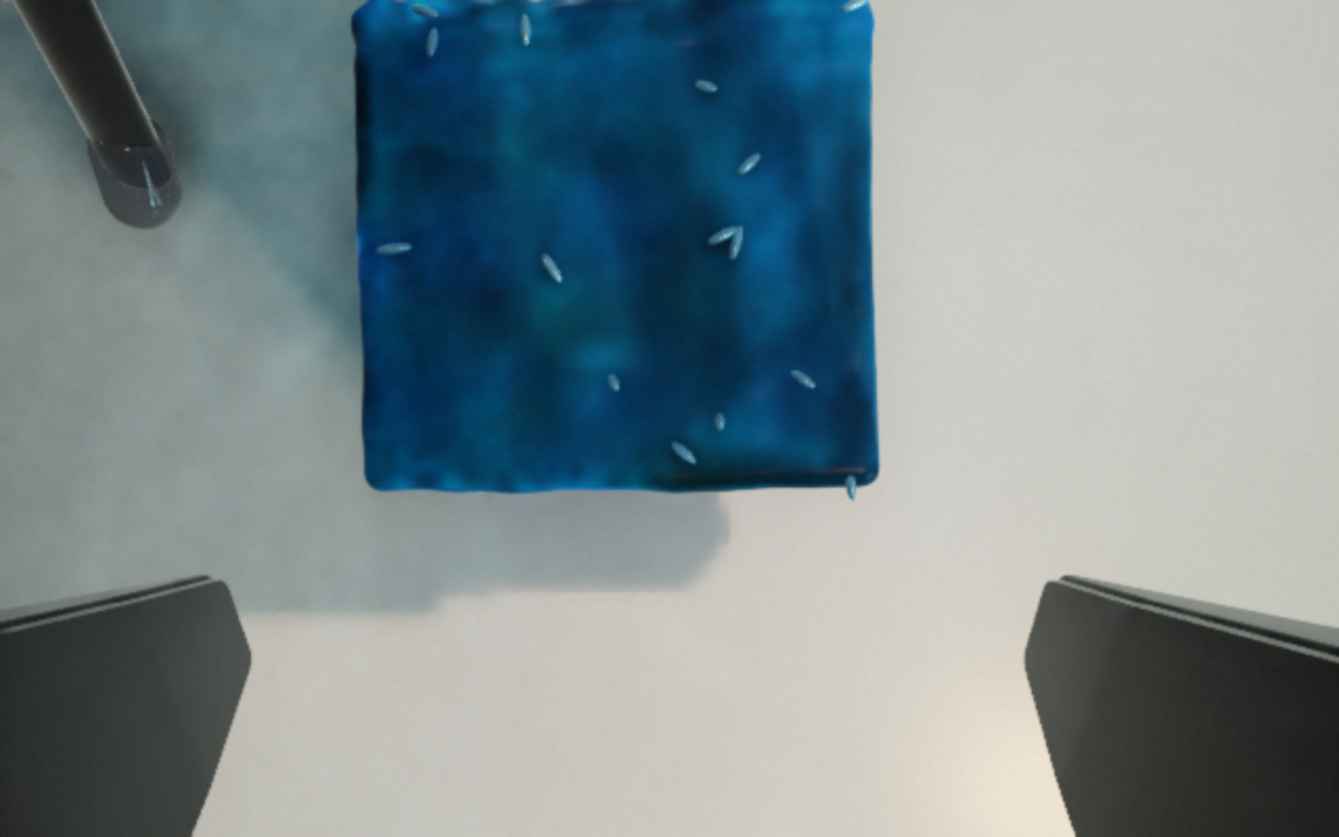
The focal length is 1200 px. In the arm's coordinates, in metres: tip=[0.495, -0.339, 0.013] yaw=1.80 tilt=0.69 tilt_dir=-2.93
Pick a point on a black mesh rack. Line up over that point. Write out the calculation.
Black mesh rack: pixel (82, 76)
Going straight down, the gripper lands at: (646, 527)
Error right in the picture ≈ -0.076 m
Error up in the picture ≈ 0.065 m
Picture right, in the arm's axes = (cos(yaw), sin(yaw)) = (cos(1.80), sin(1.80)) = (-0.227, 0.974)
Picture up, in the arm's axes = (-sin(yaw), cos(yaw)) = (-0.974, -0.227)
Move = error right · picture right + error up · picture up = -0.076 · (-0.227, 0.974) + 0.065 · (-0.974, -0.227) = (-0.046, -0.089) m
Target = tip + move = (0.495, -0.339) + (-0.046, -0.089) = (0.449, -0.428) m
Distance to move = √((-0.046)² + (-0.089)²) = 0.100 m
Lined up already (within 0.02 m)? 0.100 ≥ 0.02, so no
